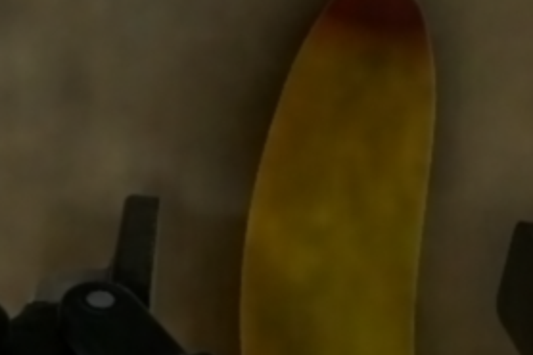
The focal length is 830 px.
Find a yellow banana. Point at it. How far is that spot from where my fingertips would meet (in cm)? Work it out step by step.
Where the fingertips would meet: at (327, 235), depth ~ 17.3 cm
Yellow banana: at (365, 246), depth ~ 15.0 cm
Ahead = object depth - fingertip depth = 15.0 - 17.3 = -2.3 cm
Right of the fingertips ~ 0.2 cm
Down from the fingertips ~ 0.1 cm
Distance = sqrt(ahead**2 + right**2 + down**2) = sqrt((-2.3)**2 + 0.2**2 + 0.1**2) = 2.3 cm
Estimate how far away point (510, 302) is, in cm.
16.2
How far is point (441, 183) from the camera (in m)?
0.180
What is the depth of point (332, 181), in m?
0.147
